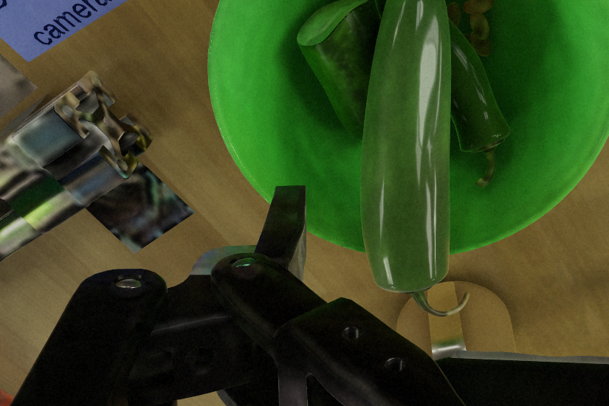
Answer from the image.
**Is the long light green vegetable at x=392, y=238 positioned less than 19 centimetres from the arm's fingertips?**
yep

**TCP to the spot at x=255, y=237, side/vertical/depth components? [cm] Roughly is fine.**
left by 10 centimetres; down by 10 centimetres; forward by 17 centimetres

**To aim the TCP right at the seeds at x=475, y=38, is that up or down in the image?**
up

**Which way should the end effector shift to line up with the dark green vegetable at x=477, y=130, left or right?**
right

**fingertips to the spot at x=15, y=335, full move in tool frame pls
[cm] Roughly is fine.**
left by 26 centimetres; down by 18 centimetres; forward by 18 centimetres

